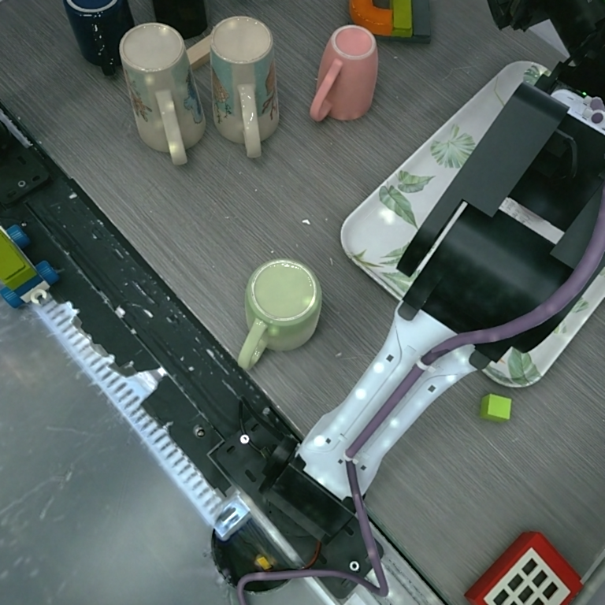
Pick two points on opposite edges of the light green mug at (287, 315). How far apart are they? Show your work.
Real size: about 8.2 cm
Edges: (245, 311), (318, 319)
Size in pixels = sqrt((318 - 245)^2 + (319 - 311)^2) = 73 px
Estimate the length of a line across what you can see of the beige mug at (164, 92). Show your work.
Real size: about 8.3 cm
Edges: (131, 101), (196, 85)
Size in pixels = sqrt((196 - 131)^2 + (101 - 85)^2) = 67 px
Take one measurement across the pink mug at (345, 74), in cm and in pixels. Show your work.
Real size: about 7.9 cm
Edges: (319, 69), (375, 81)
Size in pixels = sqrt((375 - 319)^2 + (81 - 69)^2) = 57 px
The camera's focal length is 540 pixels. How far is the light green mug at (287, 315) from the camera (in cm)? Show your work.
Distance = focal length * real size / size in pixels = 540 * 8.2 / 73 = 60.7 cm
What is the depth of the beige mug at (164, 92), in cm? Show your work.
Distance = focal length * real size / size in pixels = 540 * 8.3 / 67 = 66.9 cm
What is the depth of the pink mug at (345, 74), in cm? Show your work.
Distance = focal length * real size / size in pixels = 540 * 7.9 / 57 = 74.8 cm
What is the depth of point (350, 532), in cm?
57.0
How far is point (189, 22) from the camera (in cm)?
78.7
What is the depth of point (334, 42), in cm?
69.0
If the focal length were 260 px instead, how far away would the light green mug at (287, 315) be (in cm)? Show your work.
Distance = focal length * real size / size in pixels = 260 * 8.2 / 73 = 29.2 cm
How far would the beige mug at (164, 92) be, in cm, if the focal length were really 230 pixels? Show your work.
Distance = focal length * real size / size in pixels = 230 * 8.3 / 67 = 28.5 cm
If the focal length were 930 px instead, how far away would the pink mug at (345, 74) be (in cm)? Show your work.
Distance = focal length * real size / size in pixels = 930 * 7.9 / 57 = 128.9 cm
